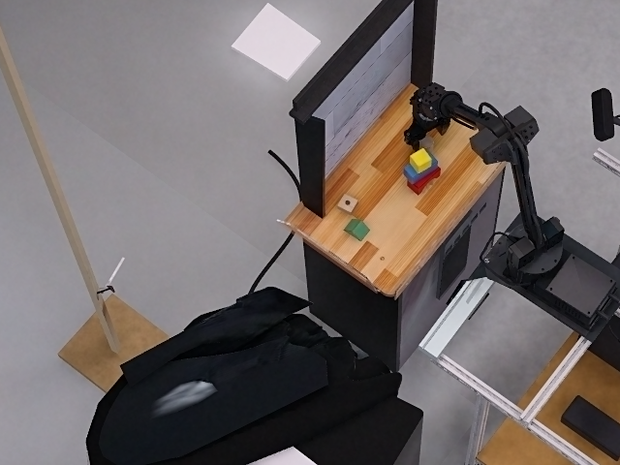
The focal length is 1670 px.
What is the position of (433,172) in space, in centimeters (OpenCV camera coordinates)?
(23.2, -11.2, 313.7)

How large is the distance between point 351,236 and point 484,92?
0.870 meters

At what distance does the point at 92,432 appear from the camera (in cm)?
301.4

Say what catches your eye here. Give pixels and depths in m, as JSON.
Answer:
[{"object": "blue block", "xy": [414, 177], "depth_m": 3.105}, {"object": "green wedge block", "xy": [356, 230], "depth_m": 3.107}]

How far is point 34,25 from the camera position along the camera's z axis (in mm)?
3971

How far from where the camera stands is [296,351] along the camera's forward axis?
9.885 feet

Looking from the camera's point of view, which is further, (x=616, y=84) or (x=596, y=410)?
(x=616, y=84)

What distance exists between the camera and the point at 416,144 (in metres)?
3.118

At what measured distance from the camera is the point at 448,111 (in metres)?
2.920

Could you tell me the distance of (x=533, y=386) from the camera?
337.3 cm

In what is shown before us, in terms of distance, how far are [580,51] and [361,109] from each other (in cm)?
96.4

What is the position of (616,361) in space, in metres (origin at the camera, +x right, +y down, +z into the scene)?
(0.614, 0.259, 3.343)

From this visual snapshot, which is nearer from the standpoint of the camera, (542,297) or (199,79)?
(542,297)

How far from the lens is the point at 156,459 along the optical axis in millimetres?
2966

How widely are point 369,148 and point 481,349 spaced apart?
0.625m

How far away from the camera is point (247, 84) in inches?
152.94

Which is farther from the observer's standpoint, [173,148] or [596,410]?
[173,148]

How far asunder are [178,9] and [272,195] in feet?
1.791
